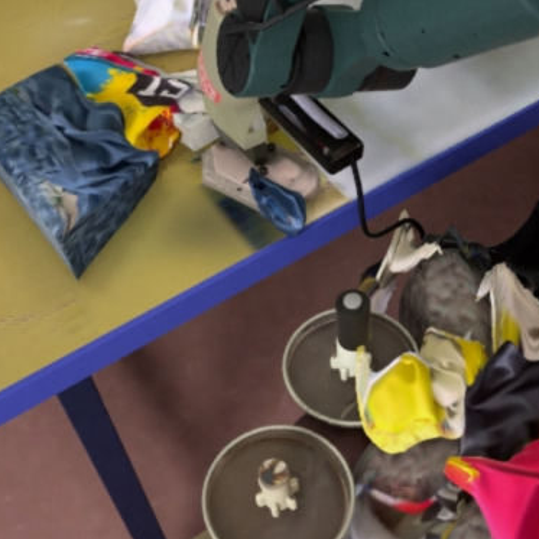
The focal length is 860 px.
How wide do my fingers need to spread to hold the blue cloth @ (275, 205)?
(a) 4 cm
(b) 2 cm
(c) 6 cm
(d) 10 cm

(a)

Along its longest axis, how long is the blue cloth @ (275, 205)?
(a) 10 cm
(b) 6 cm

(b)

